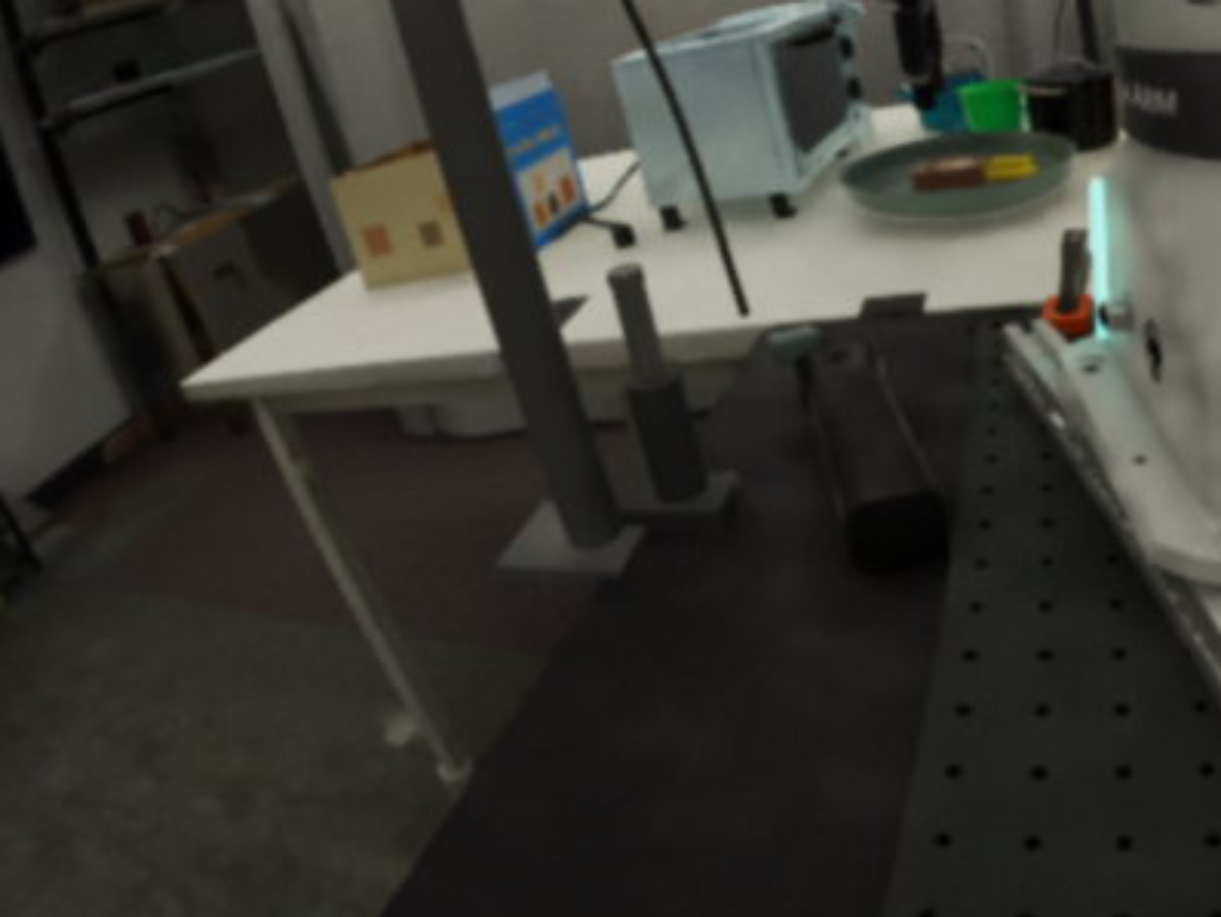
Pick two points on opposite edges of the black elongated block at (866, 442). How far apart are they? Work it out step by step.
Actual span ≈ 4.0 cm
Edge pixels: (825, 459), (907, 427)
Span in pixels = √((907 − 825)² + (459 − 427)²) = 88 px
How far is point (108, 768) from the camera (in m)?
1.525
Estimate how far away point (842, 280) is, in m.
0.730
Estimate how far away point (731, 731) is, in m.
0.295
